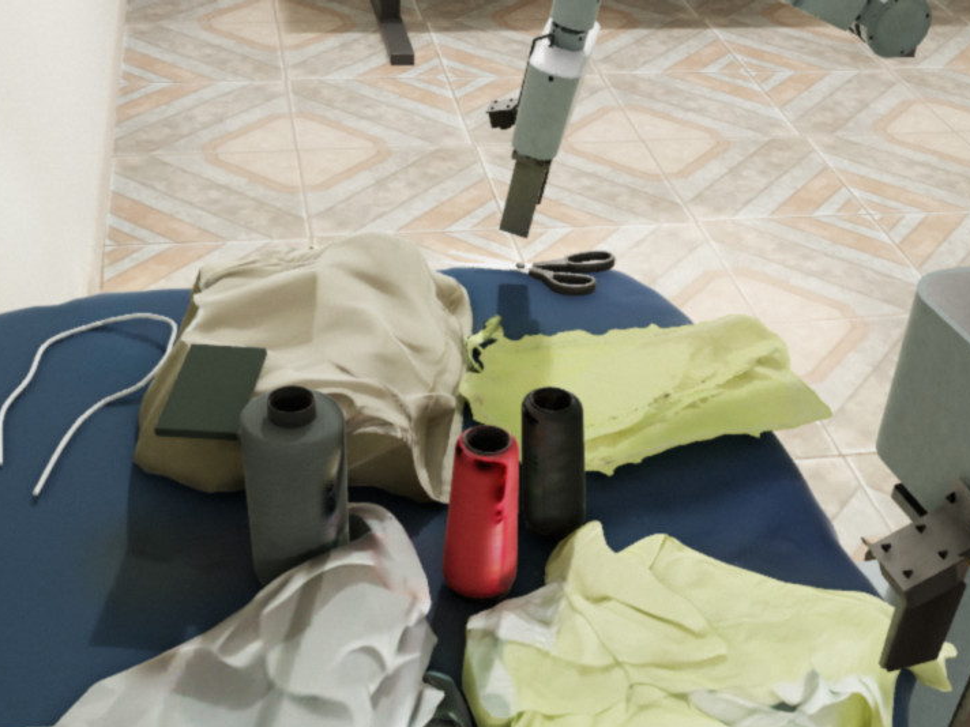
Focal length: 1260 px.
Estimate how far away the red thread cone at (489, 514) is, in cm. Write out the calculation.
Real size: about 5.0 cm
Endpoints: (448, 513), (517, 515)
Apparent size = sqrt((517 - 448)^2 + (515 - 513)^2) = 69 px
Depth = focal length * real size / apparent size = 1260 * 5.0 / 69 = 91.3 cm
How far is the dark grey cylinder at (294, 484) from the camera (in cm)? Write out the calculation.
Real size: about 7.1 cm
Endpoints: (246, 489), (347, 479)
Apparent size = sqrt((347 - 246)^2 + (489 - 479)^2) = 101 px
Depth = focal length * real size / apparent size = 1260 * 7.1 / 101 = 88.6 cm
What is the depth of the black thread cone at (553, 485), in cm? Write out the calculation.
Real size: about 12.8 cm
Endpoints: (553, 386), (553, 543)
Apparent size = 543 - 386 = 157 px
Depth = focal length * real size / apparent size = 1260 * 12.8 / 157 = 102.7 cm
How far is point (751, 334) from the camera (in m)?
1.242
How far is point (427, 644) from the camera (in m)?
0.876
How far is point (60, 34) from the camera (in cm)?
248.8
